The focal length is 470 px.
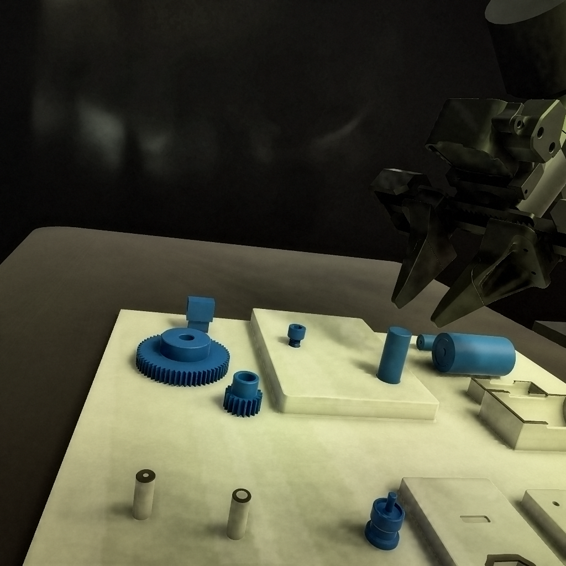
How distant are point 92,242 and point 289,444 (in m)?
0.466

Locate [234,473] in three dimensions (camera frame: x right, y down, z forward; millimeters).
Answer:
(-24, 92, 227)

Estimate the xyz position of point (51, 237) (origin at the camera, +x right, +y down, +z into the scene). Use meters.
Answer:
(-0.299, -0.058, 0.607)

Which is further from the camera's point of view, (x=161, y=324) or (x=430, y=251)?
(x=161, y=324)

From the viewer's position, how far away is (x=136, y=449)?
232 mm

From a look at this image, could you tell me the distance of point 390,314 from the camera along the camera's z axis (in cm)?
53.9

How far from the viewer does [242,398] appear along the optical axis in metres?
0.274

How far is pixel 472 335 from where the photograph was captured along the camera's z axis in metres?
0.389

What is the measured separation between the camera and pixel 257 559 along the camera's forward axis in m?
0.182

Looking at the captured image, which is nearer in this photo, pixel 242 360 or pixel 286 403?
pixel 286 403

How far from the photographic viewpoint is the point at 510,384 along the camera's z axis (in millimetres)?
363

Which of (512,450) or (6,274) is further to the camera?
(6,274)

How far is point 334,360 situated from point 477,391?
0.358 feet

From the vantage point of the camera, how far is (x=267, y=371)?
0.332 metres

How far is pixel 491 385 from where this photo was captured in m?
0.360

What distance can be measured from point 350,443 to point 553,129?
0.214 metres

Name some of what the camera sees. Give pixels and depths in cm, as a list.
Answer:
- blue rectangular plug (198, 316): 37.5 cm
- large blue cylinder (499, 357): 38.2 cm

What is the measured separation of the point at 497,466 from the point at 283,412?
12.7cm
